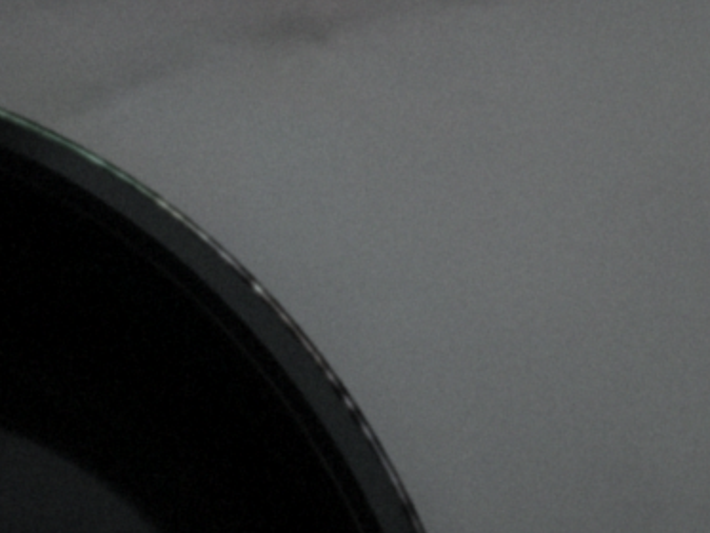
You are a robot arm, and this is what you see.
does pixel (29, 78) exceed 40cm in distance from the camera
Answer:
no
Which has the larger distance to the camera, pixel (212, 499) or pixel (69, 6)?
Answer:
Pixel (69, 6) is farther.
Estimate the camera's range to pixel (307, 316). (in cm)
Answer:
The camera is 22.5cm from pixel (307, 316).
